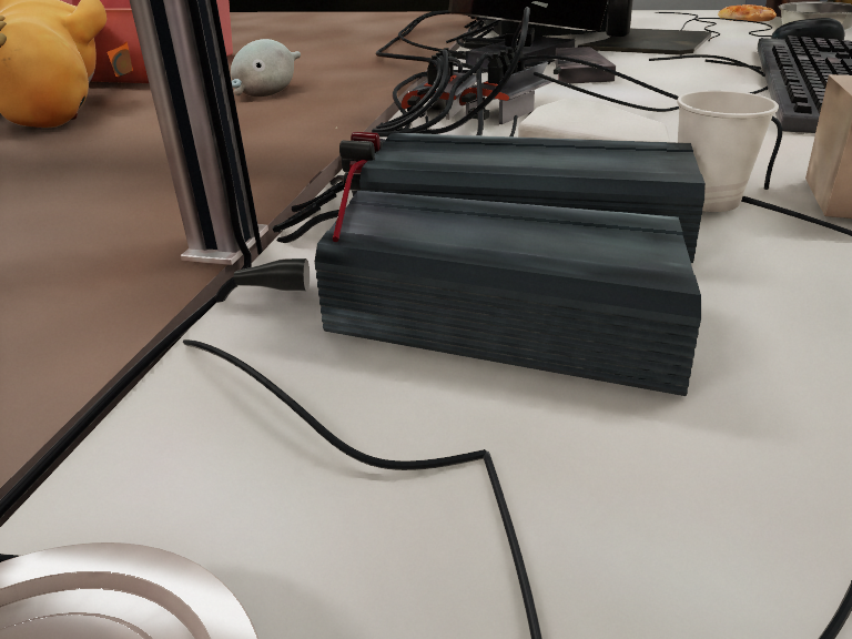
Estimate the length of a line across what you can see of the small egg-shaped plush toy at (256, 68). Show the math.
Actual size ≈ 7.7 cm
Edges: (232, 59), (290, 81)
Size in the image = √((290 - 232)² + (81 - 59)²) = 62 px
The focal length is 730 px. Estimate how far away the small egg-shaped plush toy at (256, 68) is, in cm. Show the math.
Distance = focal length · actual size / size in the image = 730 · 7.7 / 62 = 90.7 cm
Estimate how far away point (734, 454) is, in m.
0.350
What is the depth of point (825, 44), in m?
1.053
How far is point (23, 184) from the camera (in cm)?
69.6
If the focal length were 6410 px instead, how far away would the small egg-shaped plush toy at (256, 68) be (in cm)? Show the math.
Distance = focal length · actual size / size in the image = 6410 · 7.7 / 62 = 796.1 cm
